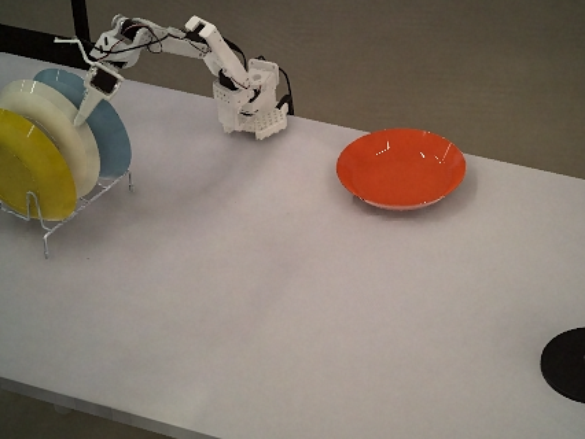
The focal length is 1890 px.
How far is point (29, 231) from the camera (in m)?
2.850
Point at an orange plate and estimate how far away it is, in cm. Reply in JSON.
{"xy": [433, 168], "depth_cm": 294.9}
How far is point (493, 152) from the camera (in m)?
4.199
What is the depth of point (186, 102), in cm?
311.1
